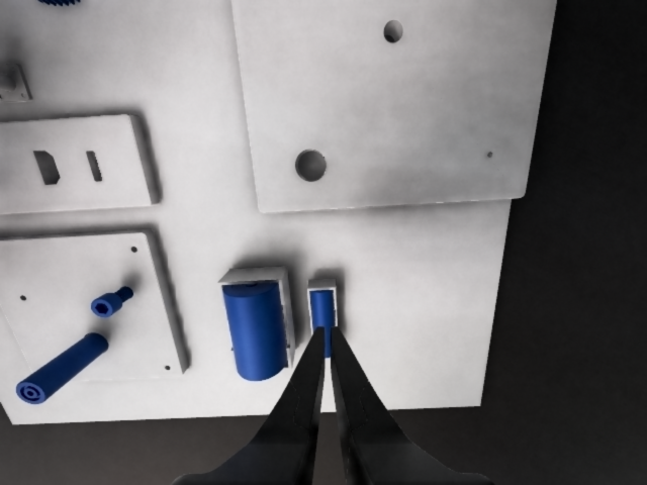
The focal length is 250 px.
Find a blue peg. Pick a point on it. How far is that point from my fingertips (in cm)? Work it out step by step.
Where the fingertips would meet: pixel (327, 333), depth ≈ 12.7 cm
Blue peg: pixel (90, 349), depth ≈ 16.5 cm
Ahead = object depth - fingertip depth = 16.5 - 12.7 = 3.8 cm
Right of the fingertips ≈ -15.5 cm
Down from the fingertips ≈ 2.4 cm
Total distance = sqrt(ahead^2 + right^2 + down^2) = sqrt(3.8^2 + (-15.5)^2 + 2.4^2) = 16.1 cm
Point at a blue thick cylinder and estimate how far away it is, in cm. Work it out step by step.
Position in the image: (264, 326)
Edges: (250, 284), (264, 379)
Size in the image = sqrt((264 - 250)^2 + (379 - 284)^2) = 96 px
Real size ≈ 5.9 cm
Depth = focal length * real size / size in the image = 250 * 5.9 / 96 = 15.4 cm
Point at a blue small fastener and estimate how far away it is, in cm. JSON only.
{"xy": [111, 301], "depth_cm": 14.8}
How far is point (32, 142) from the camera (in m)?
0.140
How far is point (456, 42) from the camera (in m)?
0.121
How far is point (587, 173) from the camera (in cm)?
15.7
